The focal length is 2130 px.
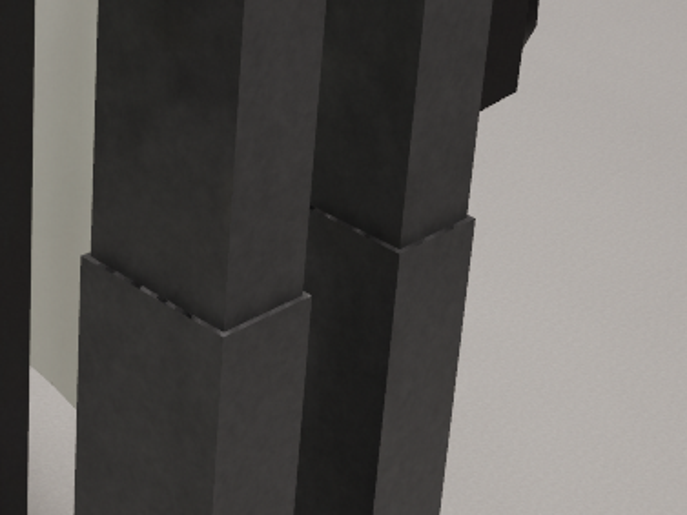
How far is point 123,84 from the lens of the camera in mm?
742

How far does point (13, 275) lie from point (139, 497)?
954 mm

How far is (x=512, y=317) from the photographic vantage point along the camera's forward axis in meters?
2.508

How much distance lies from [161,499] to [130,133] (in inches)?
5.67

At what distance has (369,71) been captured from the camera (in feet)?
2.595

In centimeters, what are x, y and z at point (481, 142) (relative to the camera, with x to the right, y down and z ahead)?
(18.9, -15.7, 291.4)

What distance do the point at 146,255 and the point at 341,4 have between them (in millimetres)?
120

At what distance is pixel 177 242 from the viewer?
74.9 cm

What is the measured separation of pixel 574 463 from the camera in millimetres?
2254

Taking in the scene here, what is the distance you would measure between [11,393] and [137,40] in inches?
43.44

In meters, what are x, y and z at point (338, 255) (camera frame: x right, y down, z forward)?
(-0.002, -0.001, 0.831)

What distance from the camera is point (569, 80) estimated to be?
3.119m

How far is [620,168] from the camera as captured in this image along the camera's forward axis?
2.878 m

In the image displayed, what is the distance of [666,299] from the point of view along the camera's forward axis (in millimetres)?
2575

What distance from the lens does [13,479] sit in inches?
72.46

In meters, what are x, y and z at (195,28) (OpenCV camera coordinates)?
(-0.049, -0.077, 0.706)
